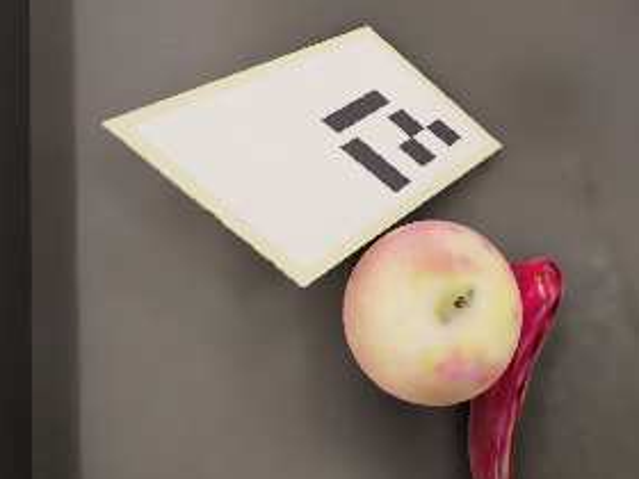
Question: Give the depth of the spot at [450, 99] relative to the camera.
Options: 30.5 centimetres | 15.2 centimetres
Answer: 30.5 centimetres

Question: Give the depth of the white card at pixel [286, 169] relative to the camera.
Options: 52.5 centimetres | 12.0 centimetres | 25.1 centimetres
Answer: 25.1 centimetres

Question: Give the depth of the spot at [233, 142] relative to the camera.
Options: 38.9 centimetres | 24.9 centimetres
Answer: 24.9 centimetres

